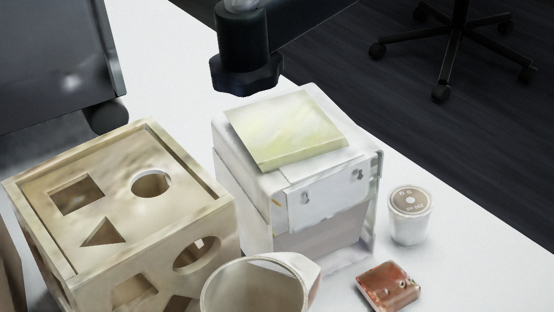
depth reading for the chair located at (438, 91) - 201 centimetres
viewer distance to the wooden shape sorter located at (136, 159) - 54 centimetres
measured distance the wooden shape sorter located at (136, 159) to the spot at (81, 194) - 7 centimetres
